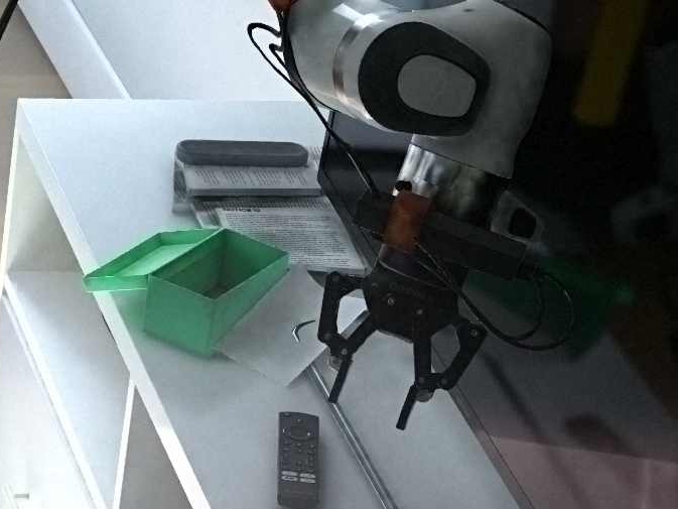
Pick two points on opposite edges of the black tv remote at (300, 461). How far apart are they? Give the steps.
Real size ~ 3.9 cm
Edge pixels: (277, 461), (319, 461)
Size in pixels = 319 - 277 = 42 px
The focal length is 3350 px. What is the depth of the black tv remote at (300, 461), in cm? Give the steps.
Distance from the camera = focal length * real size / size in pixels = 3350 * 3.9 / 42 = 311.1 cm
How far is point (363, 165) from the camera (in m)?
2.649
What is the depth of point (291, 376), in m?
3.148
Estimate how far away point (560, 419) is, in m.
2.835
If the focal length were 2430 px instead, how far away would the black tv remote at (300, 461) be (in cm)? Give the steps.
Distance from the camera = focal length * real size / size in pixels = 2430 * 3.9 / 42 = 225.6 cm
